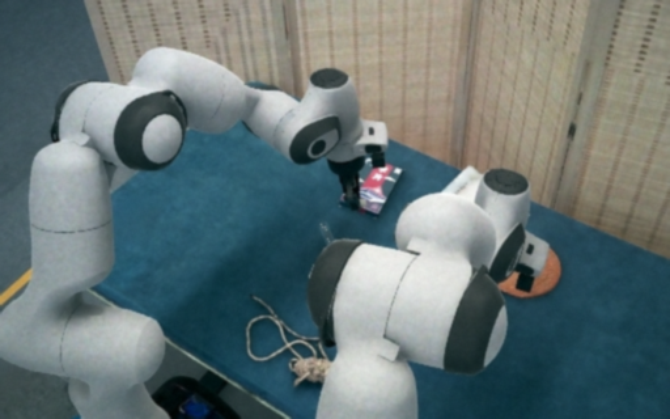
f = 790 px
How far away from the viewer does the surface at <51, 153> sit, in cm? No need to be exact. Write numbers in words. one hundred five centimetres
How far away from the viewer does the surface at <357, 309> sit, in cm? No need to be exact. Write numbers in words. eighty-two centimetres
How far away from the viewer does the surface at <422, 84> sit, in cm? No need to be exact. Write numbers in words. two hundred twenty-two centimetres
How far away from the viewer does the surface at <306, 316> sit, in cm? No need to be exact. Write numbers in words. one hundred fifty-eight centimetres
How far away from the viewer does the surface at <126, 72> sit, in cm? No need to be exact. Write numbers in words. two hundred nine centimetres
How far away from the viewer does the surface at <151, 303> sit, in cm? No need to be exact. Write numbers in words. one hundred sixty-two centimetres
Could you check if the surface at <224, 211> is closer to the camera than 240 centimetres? yes
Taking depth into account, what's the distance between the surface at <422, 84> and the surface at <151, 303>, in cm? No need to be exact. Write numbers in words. one hundred two centimetres
